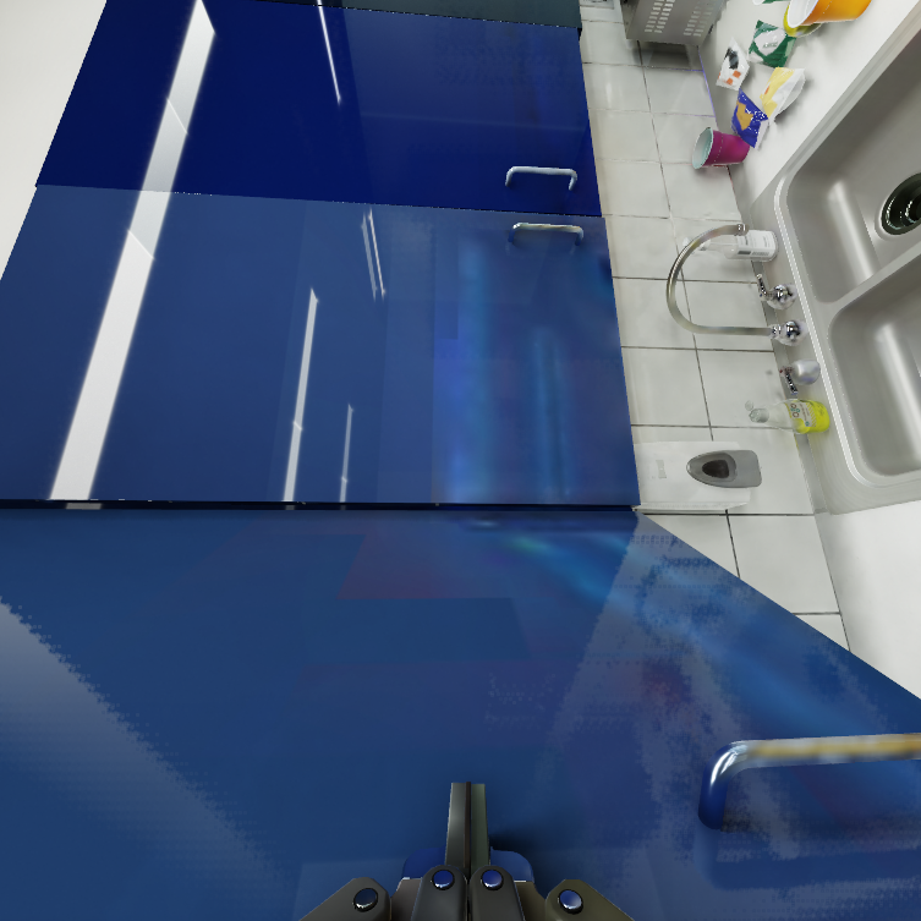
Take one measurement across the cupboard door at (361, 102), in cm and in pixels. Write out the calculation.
Actual size ≈ 83.0 cm
Opposite edges: (72, 87), (588, 115)
Size in the image = √((588 − 72)² + (115 − 87)²) = 517 px
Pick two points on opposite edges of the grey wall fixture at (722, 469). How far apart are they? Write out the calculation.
Actual size ≈ 14.3 cm
Opposite edges: (686, 469), (760, 469)
Size in the image = 760 − 686 = 74 px
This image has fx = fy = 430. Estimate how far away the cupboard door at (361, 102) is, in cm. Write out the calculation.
Distance = focal length × actual size ÷ size in the image = 430 × 83.0 ÷ 517 = 69.0 cm
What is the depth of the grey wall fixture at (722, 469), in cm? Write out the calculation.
Distance = focal length × actual size ÷ size in the image = 430 × 14.3 ÷ 74 = 83.1 cm
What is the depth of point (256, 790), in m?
0.166
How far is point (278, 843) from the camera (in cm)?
14.7
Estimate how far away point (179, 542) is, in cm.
40.3
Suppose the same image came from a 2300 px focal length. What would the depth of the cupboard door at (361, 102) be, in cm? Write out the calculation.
Distance = focal length × actual size ÷ size in the image = 2300 × 83.0 ÷ 517 = 369.2 cm
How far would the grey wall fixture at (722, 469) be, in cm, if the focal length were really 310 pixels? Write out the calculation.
Distance = focal length × actual size ÷ size in the image = 310 × 14.3 ÷ 74 = 59.9 cm
